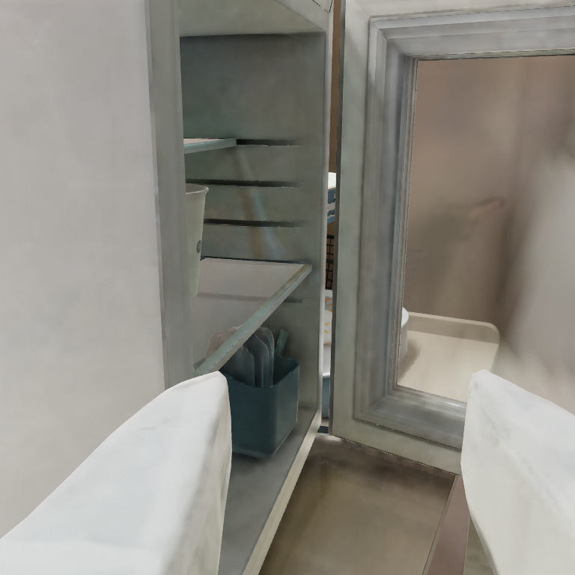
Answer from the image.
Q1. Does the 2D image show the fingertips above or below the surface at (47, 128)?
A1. Below.

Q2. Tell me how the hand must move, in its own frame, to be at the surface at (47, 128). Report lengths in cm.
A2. Left by 10.5 cm, up by 3.4 cm, forward by 18.3 cm.

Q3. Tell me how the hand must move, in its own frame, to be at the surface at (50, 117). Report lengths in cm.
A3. Left by 10.3 cm, up by 3.8 cm, forward by 18.2 cm.

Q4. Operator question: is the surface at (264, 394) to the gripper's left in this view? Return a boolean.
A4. True

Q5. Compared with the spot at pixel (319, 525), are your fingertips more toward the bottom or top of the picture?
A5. Top.

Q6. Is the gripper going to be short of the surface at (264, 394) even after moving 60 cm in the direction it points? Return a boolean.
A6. False

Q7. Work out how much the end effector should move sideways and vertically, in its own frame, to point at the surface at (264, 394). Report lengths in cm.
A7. Left by 2.5 cm, down by 19.2 cm.

